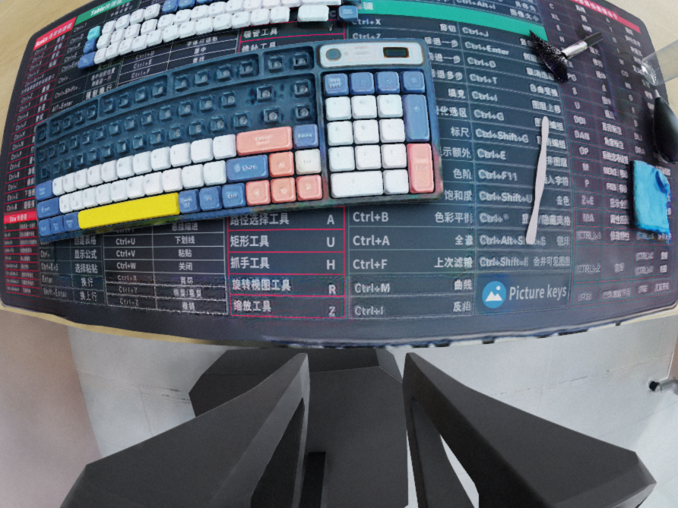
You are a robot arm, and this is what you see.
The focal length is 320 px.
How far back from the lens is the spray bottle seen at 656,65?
191mm

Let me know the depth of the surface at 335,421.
781mm

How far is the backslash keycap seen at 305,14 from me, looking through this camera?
220mm

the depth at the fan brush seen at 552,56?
218mm

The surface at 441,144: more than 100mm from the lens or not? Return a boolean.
True

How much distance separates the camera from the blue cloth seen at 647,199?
221mm

